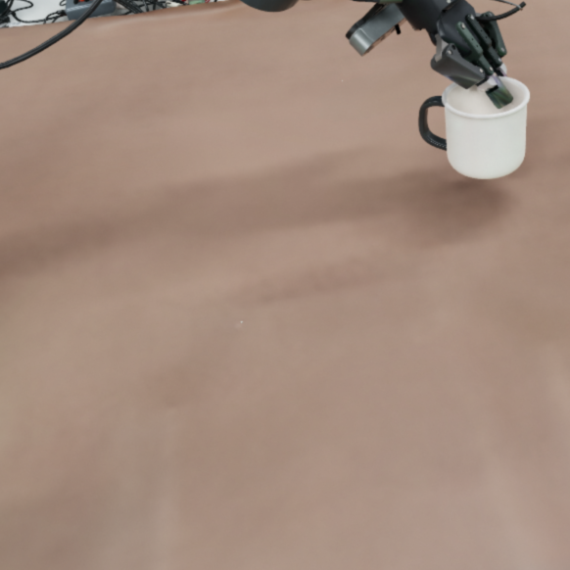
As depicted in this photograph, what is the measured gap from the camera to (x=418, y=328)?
2.326 feet

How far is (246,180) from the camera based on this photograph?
939mm

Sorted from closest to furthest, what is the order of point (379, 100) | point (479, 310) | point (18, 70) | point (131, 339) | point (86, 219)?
point (479, 310), point (131, 339), point (86, 219), point (379, 100), point (18, 70)

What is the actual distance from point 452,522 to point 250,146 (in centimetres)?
59.8

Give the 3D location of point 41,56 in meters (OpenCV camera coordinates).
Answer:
(-0.428, -0.407, 1.318)

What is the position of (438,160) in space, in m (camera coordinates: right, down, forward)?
(0.196, -0.160, 0.912)

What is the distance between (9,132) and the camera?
112.0 cm

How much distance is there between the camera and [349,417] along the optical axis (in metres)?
0.648

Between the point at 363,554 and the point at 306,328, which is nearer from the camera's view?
the point at 363,554

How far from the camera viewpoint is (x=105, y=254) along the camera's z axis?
87.0 centimetres

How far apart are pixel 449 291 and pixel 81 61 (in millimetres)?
847

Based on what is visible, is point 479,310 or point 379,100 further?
point 379,100

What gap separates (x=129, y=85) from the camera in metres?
1.186

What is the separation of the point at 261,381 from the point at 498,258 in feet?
0.925

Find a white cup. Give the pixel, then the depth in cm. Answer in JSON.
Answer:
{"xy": [491, 139], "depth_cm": 75.2}

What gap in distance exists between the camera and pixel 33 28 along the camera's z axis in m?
1.420

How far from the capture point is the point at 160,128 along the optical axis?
1.069m

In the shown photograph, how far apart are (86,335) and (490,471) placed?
0.420 m
